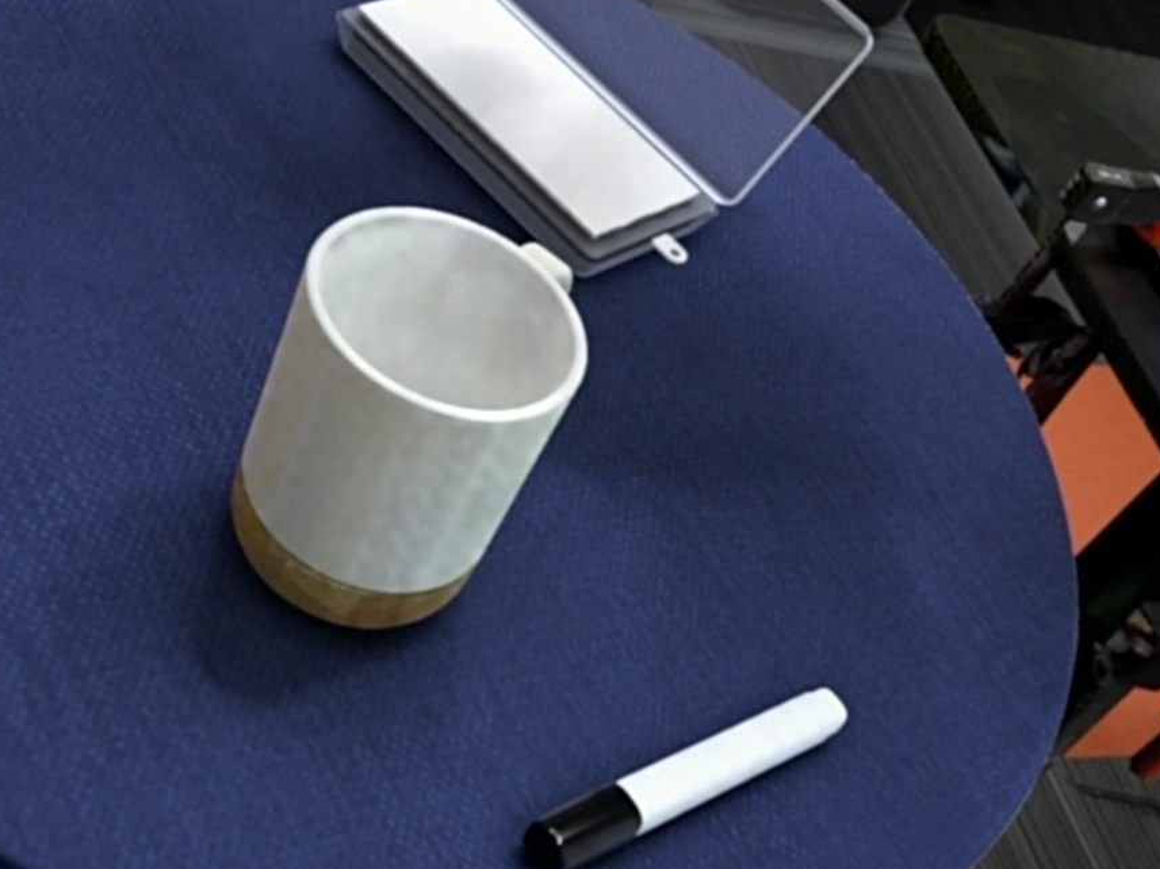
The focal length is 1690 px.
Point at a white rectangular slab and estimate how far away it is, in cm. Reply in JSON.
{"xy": [498, 58], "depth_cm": 75.9}
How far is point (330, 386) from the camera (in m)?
0.48
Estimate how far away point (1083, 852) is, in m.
1.71
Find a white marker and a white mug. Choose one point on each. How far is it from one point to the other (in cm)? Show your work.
White marker: pixel (690, 778), depth ≈ 55.4 cm
White mug: pixel (452, 375), depth ≈ 56.6 cm
Offset across the image ≈ 15.5 cm
Depth offset = 56.6 - 55.4 = 1.2 cm
Straight-line distance = √(offset across the image² + depth offset²) = √(15.5² + 1.2²) = 15.5 cm
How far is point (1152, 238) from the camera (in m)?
0.87
